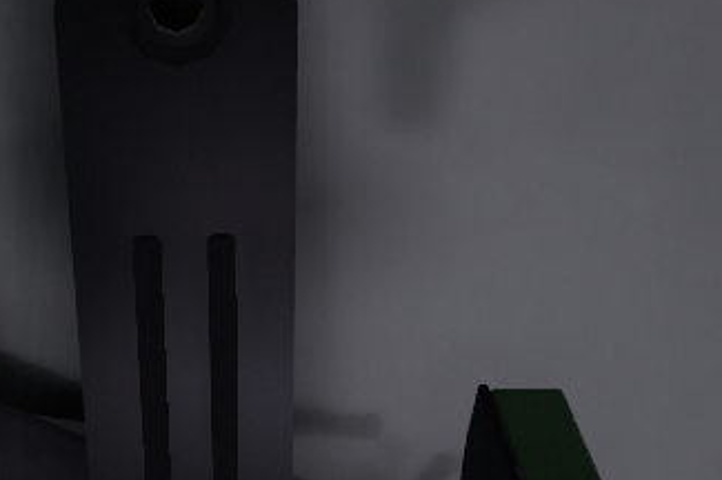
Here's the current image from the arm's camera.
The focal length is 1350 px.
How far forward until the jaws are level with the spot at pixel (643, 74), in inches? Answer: Still 2.0 in.
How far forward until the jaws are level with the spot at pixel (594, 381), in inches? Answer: Still 2.2 in.
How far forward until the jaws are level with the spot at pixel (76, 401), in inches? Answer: Still 2.5 in.
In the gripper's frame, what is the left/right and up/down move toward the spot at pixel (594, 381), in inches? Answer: The gripper should go 2.2 in right and 0.8 in down.
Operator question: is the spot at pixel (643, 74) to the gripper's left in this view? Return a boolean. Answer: False
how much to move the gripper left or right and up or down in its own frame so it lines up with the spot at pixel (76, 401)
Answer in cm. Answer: To center the spot at pixel (76, 401) on the tool axis, the gripper moves 2.4 cm left and 2.8 cm down.
